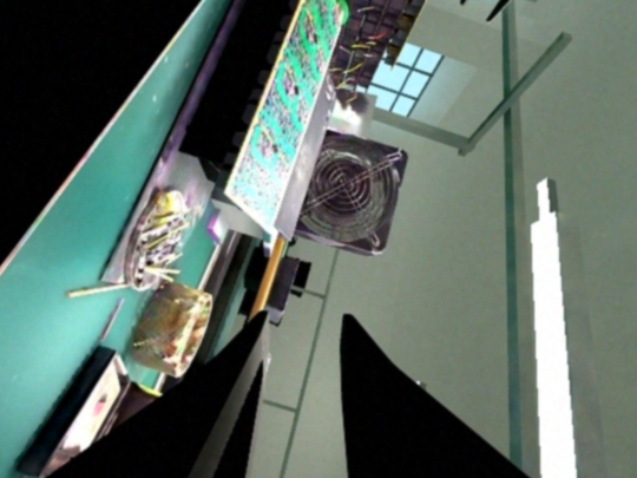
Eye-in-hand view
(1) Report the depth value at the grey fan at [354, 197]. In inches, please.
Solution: About 21.0 inches.
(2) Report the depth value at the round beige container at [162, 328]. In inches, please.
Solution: About 13.7 inches.
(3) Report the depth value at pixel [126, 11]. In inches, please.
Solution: About 52.4 inches.
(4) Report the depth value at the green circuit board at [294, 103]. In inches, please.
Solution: About 14.0 inches.
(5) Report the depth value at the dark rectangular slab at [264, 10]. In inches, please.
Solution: About 13.0 inches.
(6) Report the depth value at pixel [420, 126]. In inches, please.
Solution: About 57.7 inches.
